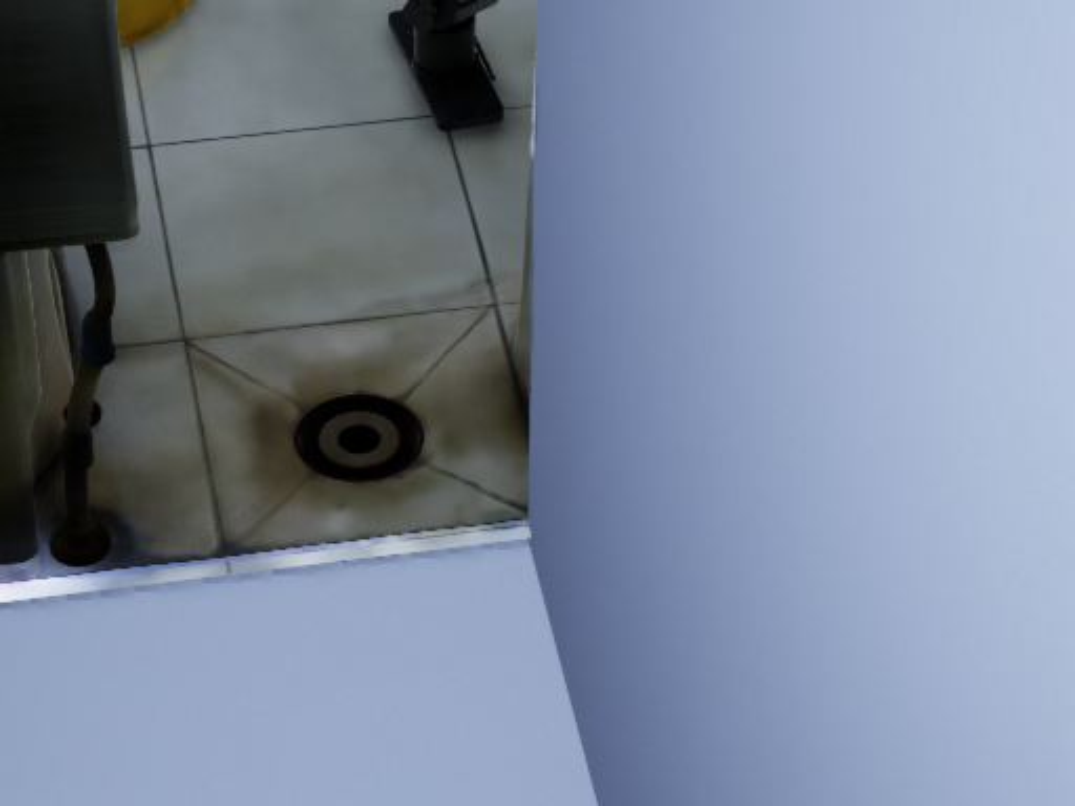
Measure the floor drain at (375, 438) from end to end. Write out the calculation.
Physical size ≈ 11.9 cm
Opposite edges: (293, 438), (423, 438)
Size in the image = 423 - 293 = 130 px
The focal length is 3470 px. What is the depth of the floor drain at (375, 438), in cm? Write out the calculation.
Depth = focal length × physical size / size in the image = 3470 × 11.9 / 130 = 317.6 cm
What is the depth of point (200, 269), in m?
3.332
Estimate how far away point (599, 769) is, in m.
2.832
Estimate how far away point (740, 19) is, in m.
1.982
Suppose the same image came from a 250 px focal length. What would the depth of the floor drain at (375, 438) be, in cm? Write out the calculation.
Depth = focal length × physical size / size in the image = 250 × 11.9 / 130 = 22.9 cm
